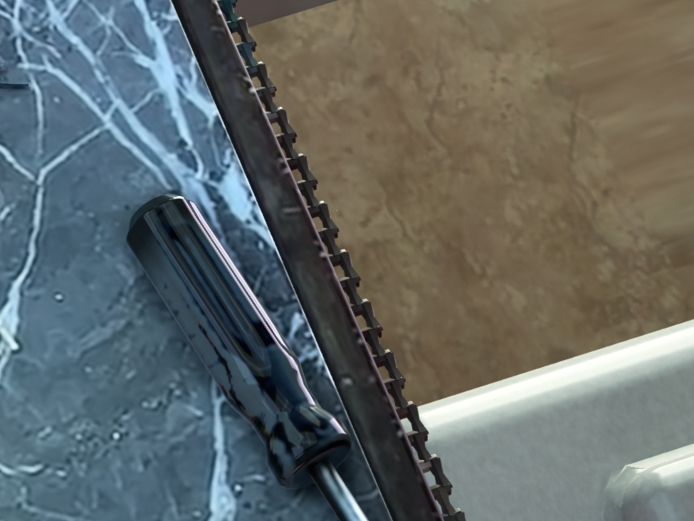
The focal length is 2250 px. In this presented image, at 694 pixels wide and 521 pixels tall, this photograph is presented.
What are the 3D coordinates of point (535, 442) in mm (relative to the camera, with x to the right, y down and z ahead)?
(111, 108, 1331)

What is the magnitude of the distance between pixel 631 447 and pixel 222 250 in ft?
2.635

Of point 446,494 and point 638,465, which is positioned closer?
point 446,494

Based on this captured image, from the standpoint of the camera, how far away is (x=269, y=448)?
538 millimetres

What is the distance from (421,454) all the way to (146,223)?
9.3 centimetres

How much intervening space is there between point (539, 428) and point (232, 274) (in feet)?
2.622

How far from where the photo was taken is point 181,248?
0.555 meters

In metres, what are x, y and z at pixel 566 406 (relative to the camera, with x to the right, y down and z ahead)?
(0.131, 0.087, 1.343)

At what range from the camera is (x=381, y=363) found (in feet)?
1.943

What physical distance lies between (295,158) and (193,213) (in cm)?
6.3

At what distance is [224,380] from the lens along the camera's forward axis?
54.6cm

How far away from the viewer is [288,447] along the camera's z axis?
0.533 m

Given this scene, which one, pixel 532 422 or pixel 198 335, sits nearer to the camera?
pixel 198 335

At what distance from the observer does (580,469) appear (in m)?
1.324

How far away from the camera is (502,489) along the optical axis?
4.318 ft

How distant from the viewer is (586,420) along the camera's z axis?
4.392 feet

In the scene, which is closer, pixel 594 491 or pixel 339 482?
pixel 339 482

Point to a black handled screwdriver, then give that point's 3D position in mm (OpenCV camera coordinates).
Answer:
[193, 273], at (-38, 3, 552)
